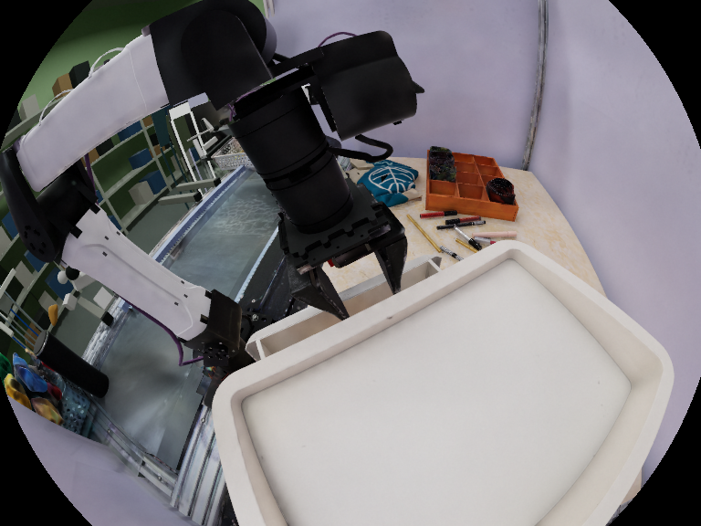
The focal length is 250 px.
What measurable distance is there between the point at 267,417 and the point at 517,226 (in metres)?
0.708

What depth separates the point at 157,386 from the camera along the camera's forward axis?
39.2 centimetres

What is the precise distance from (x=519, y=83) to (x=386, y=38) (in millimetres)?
970

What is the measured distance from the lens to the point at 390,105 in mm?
136

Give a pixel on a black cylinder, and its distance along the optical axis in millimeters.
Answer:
(95,377), 341 millimeters

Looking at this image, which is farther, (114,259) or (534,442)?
(114,259)

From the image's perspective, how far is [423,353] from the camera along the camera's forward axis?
0.150 m

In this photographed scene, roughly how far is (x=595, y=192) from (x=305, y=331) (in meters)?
0.771

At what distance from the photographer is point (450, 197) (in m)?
0.616

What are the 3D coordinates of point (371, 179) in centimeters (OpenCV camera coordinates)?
(6.4, -25.8, 75.5)

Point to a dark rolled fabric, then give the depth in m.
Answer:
(496, 189), 0.610 m

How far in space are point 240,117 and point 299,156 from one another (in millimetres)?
48

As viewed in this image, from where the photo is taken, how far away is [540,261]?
16.9 centimetres

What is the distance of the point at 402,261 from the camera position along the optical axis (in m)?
0.215

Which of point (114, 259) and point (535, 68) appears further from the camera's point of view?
point (535, 68)

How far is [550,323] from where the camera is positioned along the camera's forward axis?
146 millimetres

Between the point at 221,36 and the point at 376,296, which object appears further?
the point at 376,296

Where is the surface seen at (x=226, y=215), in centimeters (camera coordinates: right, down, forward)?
(-44.5, -17.2, 82.8)

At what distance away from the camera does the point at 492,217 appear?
0.616m
